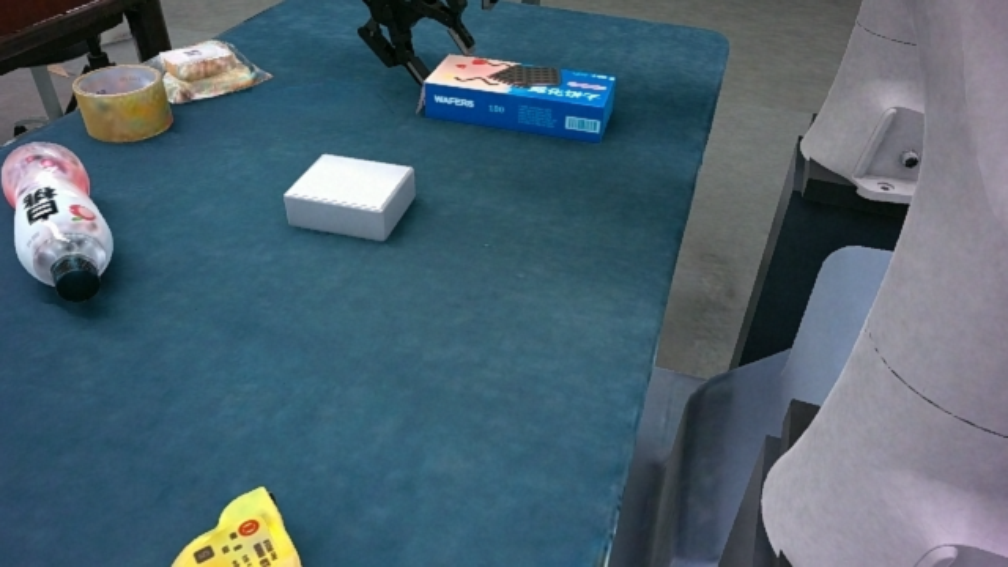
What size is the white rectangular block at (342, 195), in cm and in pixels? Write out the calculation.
Actual size ≈ 11.0 cm
Endpoints: (290, 187), (409, 206)
Size in the image = √((409 − 290)² + (206 − 187)²) = 121 px
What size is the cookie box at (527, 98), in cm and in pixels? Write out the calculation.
Actual size ≈ 22.2 cm
Endpoints: (422, 85), (612, 110)
Size in the image = √((612 − 422)² + (110 − 85)²) = 192 px
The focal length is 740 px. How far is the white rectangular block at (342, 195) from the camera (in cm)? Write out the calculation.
Distance from the camera = focal length × actual size / size in the image = 740 × 11.0 / 121 = 67.3 cm
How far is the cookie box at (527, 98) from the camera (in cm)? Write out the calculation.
Distance from the camera = focal length × actual size / size in the image = 740 × 22.2 / 192 = 85.6 cm
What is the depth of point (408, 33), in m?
0.90
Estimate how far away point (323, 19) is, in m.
1.15
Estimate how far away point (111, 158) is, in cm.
77.7
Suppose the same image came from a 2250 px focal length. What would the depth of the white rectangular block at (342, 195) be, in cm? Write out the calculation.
Distance from the camera = focal length × actual size / size in the image = 2250 × 11.0 / 121 = 204.5 cm
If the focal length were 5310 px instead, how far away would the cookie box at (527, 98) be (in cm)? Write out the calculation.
Distance from the camera = focal length × actual size / size in the image = 5310 × 22.2 / 192 = 614.0 cm
